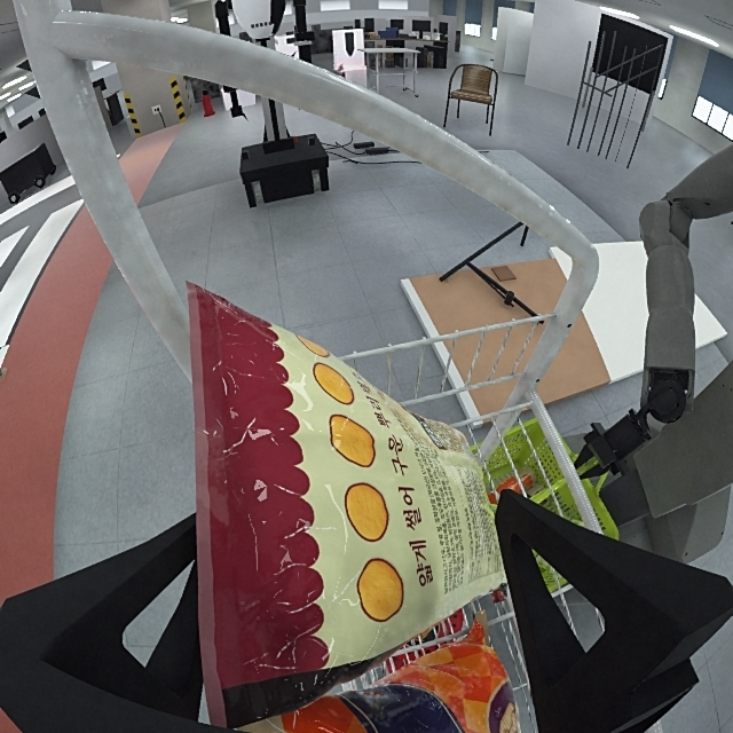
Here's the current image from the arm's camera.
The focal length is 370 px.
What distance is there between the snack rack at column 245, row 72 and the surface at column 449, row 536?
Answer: Around 18.2 centimeters.
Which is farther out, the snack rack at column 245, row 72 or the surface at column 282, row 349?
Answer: The surface at column 282, row 349.
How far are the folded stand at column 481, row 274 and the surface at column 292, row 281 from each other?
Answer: Around 92.3 centimeters.
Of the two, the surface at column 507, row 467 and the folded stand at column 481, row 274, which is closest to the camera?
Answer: The surface at column 507, row 467.
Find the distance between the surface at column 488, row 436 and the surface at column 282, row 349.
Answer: Around 34.7 centimeters.
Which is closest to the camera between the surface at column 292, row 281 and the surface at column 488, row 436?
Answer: The surface at column 488, row 436.
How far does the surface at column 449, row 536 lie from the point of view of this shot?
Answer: Around 13.5 centimeters.
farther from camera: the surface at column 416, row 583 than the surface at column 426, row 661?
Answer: No.
